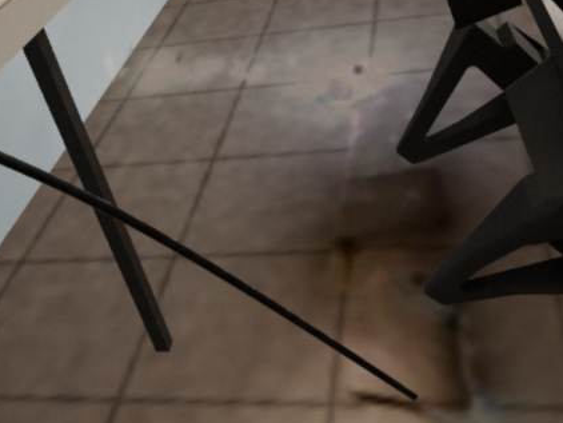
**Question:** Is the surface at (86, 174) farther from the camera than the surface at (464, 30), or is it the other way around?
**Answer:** The surface at (86, 174)

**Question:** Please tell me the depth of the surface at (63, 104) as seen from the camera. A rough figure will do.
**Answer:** Approx. 1.02 m

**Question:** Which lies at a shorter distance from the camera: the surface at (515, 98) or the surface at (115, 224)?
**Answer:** The surface at (515, 98)

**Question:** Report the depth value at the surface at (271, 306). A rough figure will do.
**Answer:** Approx. 0.60 m

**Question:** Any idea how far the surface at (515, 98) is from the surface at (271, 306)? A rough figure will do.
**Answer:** Approx. 0.36 m

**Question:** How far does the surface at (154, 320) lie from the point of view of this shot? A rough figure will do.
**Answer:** Approx. 1.30 m

